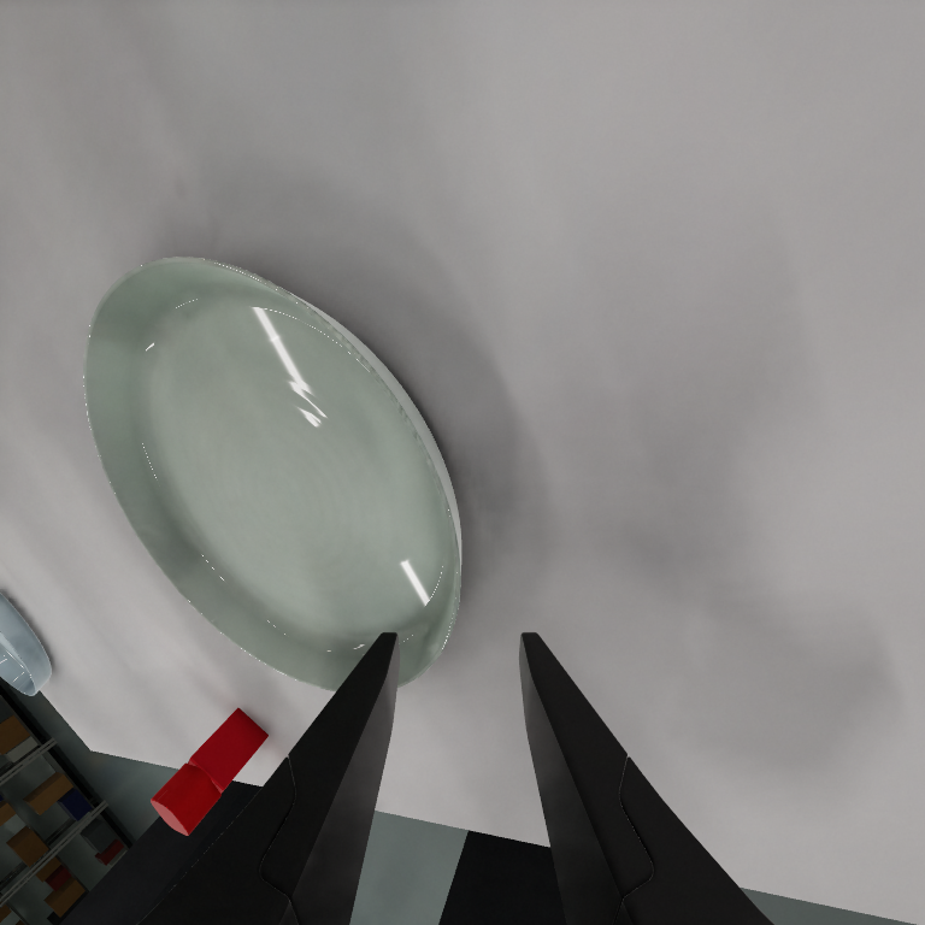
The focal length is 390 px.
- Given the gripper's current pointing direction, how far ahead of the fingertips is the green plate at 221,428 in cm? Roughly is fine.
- 9 centimetres
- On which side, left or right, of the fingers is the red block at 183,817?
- Left
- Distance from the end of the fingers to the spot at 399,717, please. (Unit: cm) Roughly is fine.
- 14 centimetres
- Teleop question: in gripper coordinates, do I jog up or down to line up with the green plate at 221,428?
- Up
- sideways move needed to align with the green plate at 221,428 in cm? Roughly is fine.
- Left: 10 centimetres
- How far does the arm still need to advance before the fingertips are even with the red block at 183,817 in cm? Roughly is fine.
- 6 centimetres
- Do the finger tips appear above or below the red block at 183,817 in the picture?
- Above
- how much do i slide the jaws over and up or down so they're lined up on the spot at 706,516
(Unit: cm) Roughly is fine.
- Right: 7 centimetres; up: 3 centimetres
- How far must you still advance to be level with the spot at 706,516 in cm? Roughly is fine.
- 2 centimetres
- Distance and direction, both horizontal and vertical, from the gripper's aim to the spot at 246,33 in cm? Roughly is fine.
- Left: 6 centimetres; up: 15 centimetres
